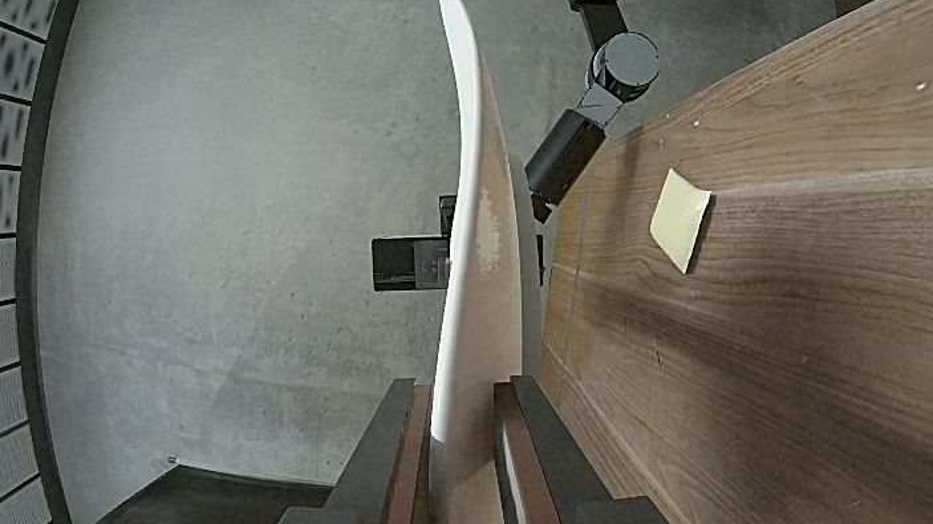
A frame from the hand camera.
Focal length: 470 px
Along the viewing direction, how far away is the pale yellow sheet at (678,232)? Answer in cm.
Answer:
40.0
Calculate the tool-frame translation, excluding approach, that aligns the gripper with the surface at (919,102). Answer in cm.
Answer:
right 23.2 / up 11.1
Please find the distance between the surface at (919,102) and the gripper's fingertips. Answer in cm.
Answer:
26.8
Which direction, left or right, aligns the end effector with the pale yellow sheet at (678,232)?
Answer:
right
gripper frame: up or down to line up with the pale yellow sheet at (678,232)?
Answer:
up
